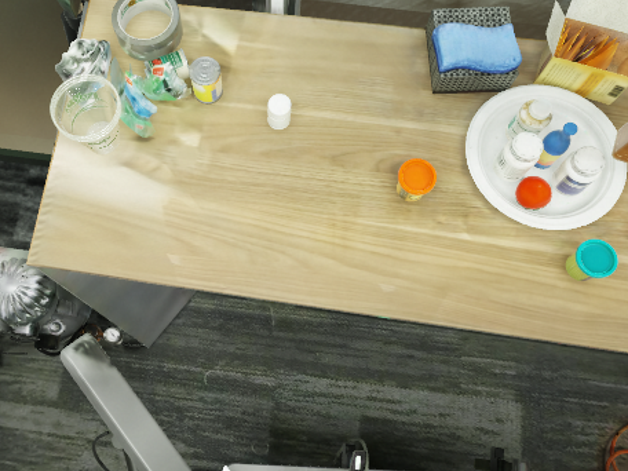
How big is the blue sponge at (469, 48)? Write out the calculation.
Real size ~ 11.4 cm
Opposite edges: (433, 48), (518, 48)
Apparent size = 518 - 433 = 85 px
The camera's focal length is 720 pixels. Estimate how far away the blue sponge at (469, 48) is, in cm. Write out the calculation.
Depth = focal length * real size / apparent size = 720 * 11.4 / 85 = 96.6 cm
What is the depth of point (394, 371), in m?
1.975
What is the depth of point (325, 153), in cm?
105.8
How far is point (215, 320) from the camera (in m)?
2.055
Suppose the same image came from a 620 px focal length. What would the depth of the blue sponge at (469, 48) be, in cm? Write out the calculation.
Depth = focal length * real size / apparent size = 620 * 11.4 / 85 = 83.2 cm
